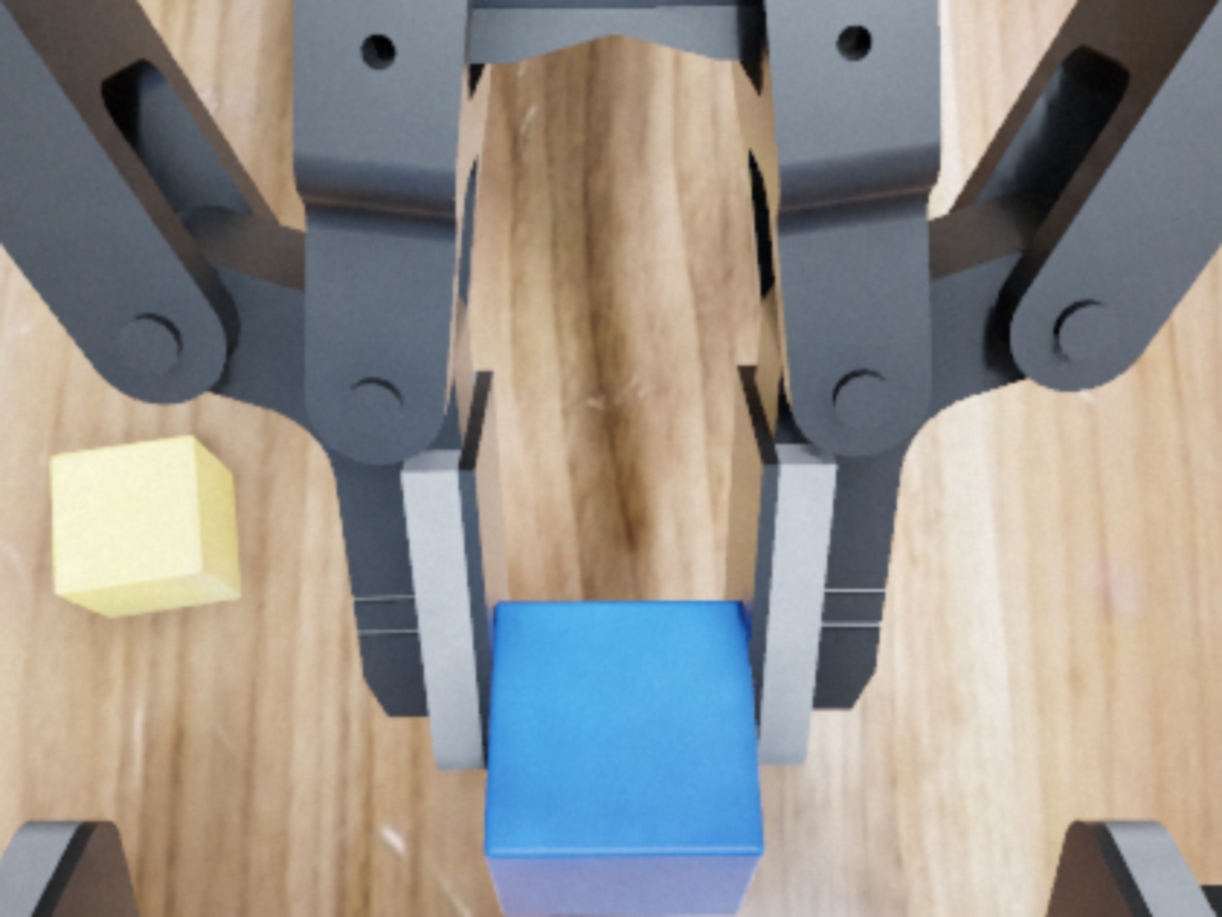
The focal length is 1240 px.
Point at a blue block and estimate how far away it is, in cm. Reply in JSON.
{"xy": [648, 784], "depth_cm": 11.3}
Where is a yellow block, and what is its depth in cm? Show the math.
Location: (114, 564)
Endpoints: (52, 540), (234, 514)
Size in the image = √((234 − 52)² + (540 − 514)²) = 184 px
Physical size ≈ 3.4 cm
Depth = focal length × physical size / size in the image = 1240 × 3.4 / 184 = 22.9 cm
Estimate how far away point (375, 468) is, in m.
0.114
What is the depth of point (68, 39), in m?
0.097
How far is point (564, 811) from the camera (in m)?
0.112
